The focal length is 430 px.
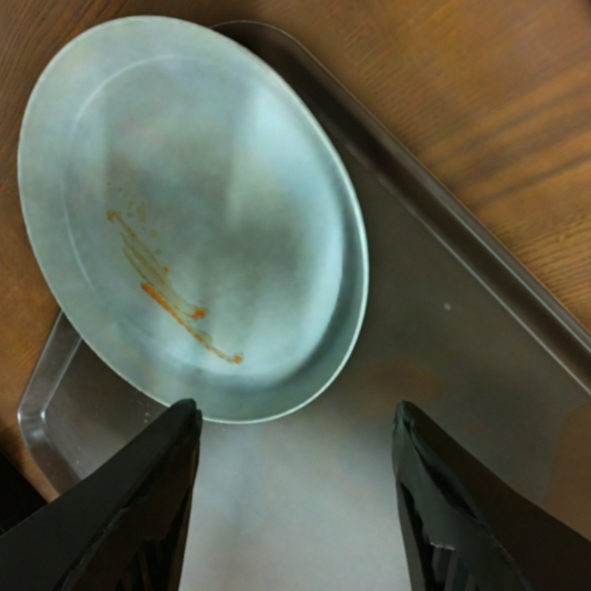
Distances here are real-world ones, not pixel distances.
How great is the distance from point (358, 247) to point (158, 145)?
0.343ft

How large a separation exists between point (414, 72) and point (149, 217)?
13.8 cm

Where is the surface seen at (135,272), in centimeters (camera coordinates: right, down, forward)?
(-8.8, -1.3, 23.5)

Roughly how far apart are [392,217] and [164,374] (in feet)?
0.52

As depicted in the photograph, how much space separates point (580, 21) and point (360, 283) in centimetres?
10.6

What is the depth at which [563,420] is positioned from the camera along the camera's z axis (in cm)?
16.2

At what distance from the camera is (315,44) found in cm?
16.5

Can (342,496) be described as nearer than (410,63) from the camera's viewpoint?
No

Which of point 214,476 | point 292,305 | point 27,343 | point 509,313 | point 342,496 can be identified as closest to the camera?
point 509,313

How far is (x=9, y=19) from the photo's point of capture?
0.24 m

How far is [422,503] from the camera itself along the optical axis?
7.5cm

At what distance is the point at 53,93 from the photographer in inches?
7.48

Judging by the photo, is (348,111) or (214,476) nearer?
(348,111)

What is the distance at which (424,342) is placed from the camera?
17.9 cm

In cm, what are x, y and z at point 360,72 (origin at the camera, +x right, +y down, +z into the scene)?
(2.5, -8.4, 16.0)

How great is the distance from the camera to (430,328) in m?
0.18

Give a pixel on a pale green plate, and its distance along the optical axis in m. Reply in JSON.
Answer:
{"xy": [158, 234], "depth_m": 0.217}

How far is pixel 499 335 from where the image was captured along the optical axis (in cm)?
16.4
